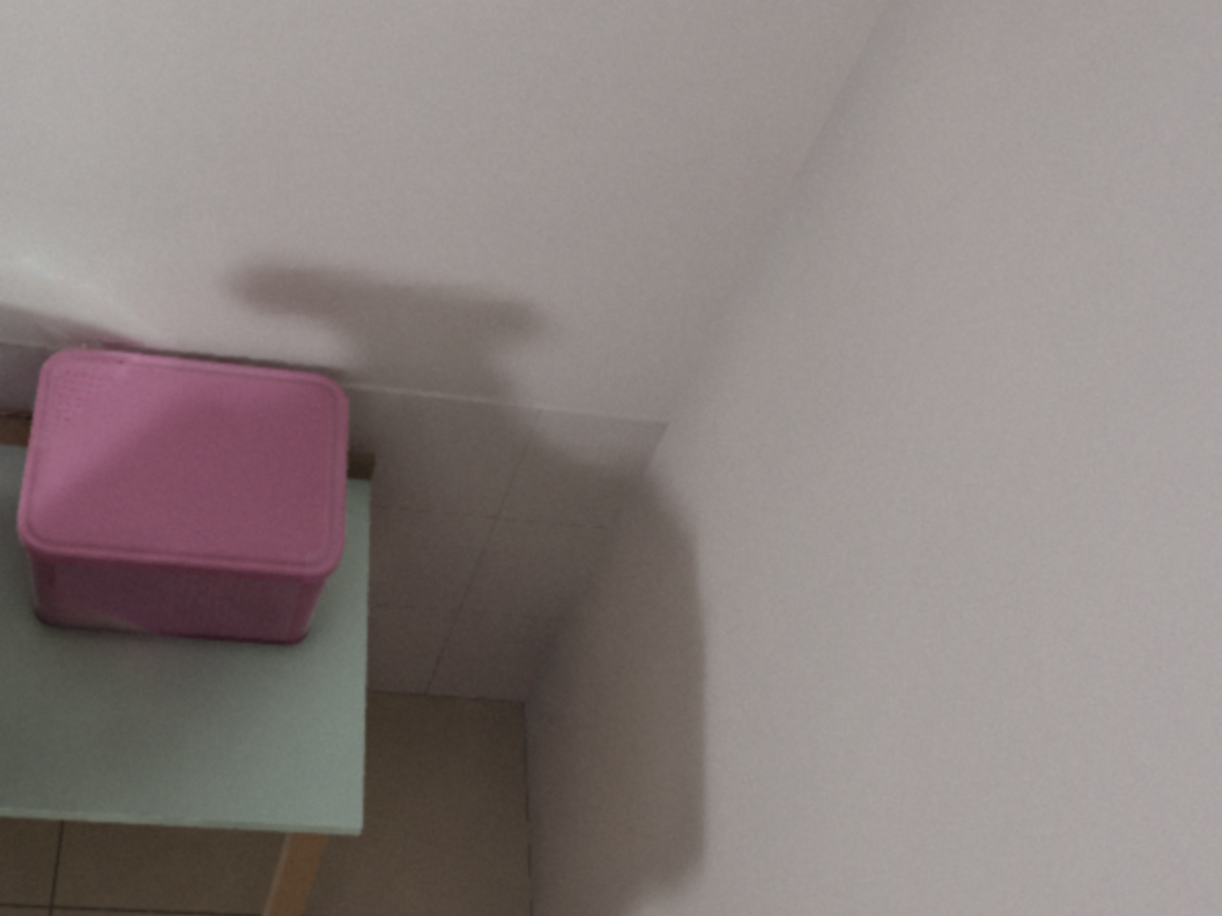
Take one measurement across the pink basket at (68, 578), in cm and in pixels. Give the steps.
Physical size ≈ 35.4 cm
Edge pixels: (31, 580), (318, 605)
Size in the image = √((318 - 31)² + (605 - 580)²) = 288 px
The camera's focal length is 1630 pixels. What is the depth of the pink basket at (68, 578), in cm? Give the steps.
Depth = focal length · physical size / size in the image = 1630 · 35.4 / 288 = 200.4 cm
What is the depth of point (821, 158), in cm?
183.9
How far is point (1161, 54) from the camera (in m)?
1.194
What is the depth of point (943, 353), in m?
1.491
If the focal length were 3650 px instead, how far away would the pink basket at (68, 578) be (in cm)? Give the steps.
Depth = focal length · physical size / size in the image = 3650 · 35.4 / 288 = 448.6 cm
